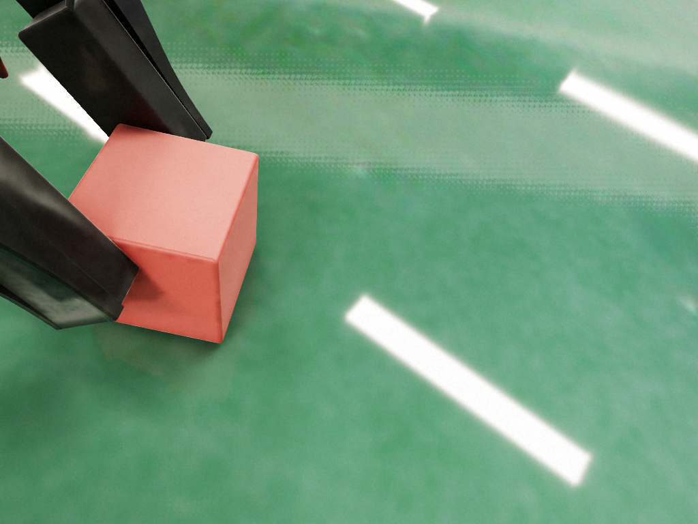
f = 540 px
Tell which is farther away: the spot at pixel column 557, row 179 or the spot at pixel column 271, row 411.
spot at pixel column 557, row 179
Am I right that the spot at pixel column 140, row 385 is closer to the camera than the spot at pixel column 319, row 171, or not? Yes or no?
yes
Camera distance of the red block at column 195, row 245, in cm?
11.5
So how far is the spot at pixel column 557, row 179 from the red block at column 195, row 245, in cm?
14.4
